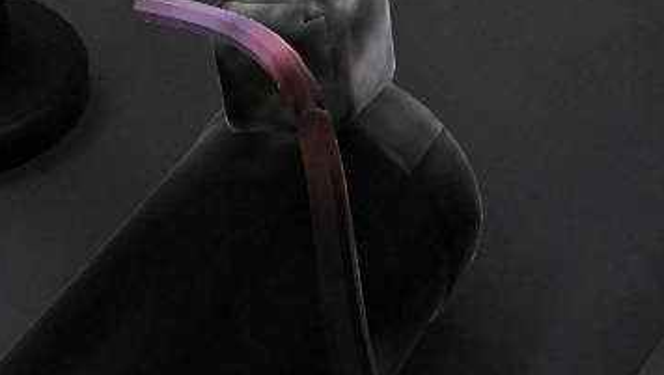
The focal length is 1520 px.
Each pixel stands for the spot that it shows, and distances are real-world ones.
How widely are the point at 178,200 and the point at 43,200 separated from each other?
0.220ft

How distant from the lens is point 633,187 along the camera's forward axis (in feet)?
0.821

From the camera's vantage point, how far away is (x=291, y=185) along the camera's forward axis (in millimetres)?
187

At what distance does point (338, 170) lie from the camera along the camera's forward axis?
146 millimetres

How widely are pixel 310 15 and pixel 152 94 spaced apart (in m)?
0.091

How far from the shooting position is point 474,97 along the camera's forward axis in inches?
10.63

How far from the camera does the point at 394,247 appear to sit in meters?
0.191

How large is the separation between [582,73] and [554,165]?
1.12 inches

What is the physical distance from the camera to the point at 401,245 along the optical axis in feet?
0.629

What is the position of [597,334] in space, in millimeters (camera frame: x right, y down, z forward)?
(39, 22, 224)

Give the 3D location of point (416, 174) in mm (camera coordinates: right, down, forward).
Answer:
(11, -2, 197)

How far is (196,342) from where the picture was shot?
0.551 feet

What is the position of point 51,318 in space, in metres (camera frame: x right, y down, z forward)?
(-0.031, 0.015, 0.175)

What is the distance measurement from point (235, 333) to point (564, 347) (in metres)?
0.068

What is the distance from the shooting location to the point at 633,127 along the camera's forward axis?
0.863 feet

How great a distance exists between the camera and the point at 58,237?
0.241 meters
